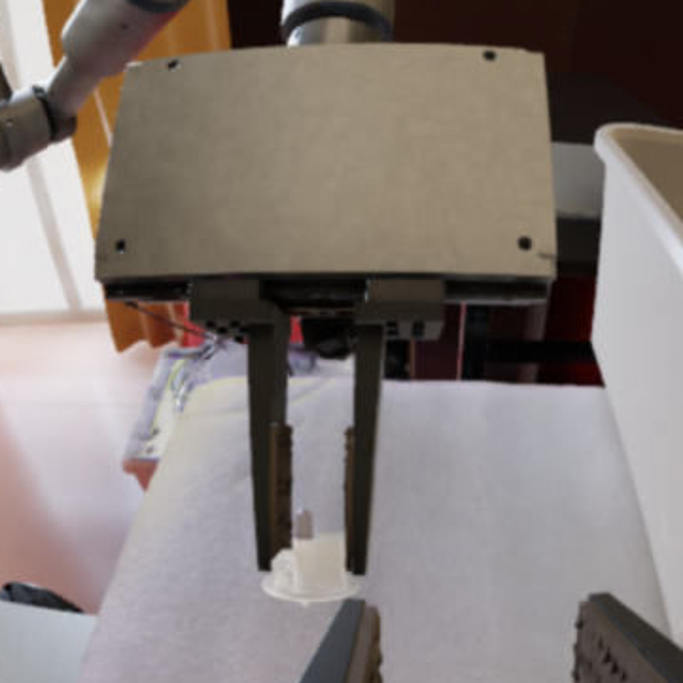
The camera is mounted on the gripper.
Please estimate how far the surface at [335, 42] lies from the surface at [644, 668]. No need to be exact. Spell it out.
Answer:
eight inches
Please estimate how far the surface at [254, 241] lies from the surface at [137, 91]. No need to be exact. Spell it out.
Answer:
three inches
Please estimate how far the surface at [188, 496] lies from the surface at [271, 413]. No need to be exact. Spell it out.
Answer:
five inches
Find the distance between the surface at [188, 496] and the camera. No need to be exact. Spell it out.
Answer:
twelve inches
